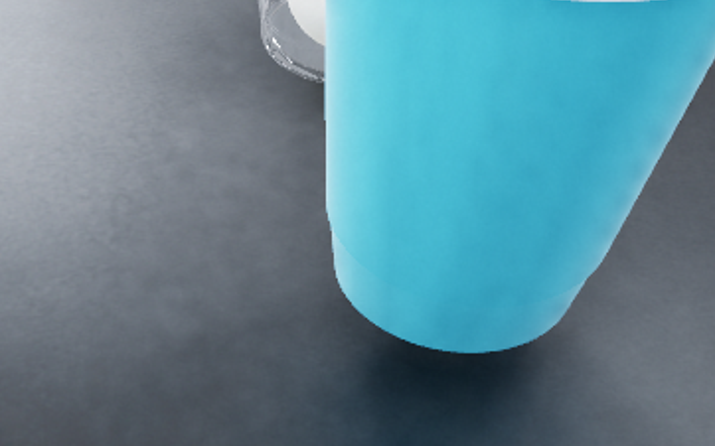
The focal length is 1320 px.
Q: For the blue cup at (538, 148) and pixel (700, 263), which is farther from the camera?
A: pixel (700, 263)
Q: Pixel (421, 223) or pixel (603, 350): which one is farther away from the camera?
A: pixel (603, 350)
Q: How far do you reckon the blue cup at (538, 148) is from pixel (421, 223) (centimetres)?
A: 3.4
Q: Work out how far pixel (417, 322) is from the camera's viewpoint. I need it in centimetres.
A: 29.8
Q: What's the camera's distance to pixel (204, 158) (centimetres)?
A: 37.2
